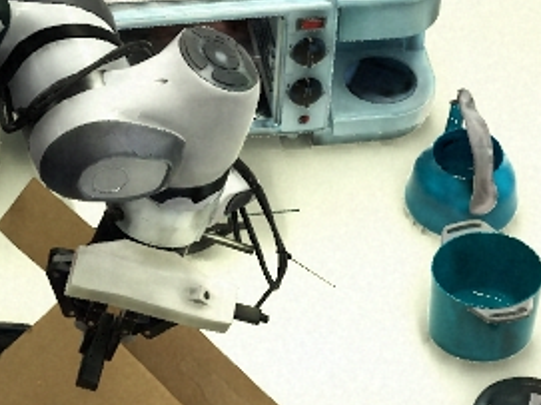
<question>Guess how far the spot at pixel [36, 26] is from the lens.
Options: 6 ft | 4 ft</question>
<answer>6 ft</answer>
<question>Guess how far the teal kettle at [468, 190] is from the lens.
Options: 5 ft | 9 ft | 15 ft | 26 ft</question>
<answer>9 ft</answer>
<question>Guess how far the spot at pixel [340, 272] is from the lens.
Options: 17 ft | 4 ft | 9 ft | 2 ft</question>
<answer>9 ft</answer>
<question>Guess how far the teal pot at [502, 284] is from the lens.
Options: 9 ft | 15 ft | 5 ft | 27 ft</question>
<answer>9 ft</answer>
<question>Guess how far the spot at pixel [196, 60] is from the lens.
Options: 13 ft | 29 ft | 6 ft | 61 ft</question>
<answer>6 ft</answer>
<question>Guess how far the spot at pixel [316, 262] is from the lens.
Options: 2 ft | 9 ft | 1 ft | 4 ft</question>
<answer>9 ft</answer>
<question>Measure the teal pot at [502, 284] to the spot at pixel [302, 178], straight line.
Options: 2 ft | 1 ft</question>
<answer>1 ft</answer>
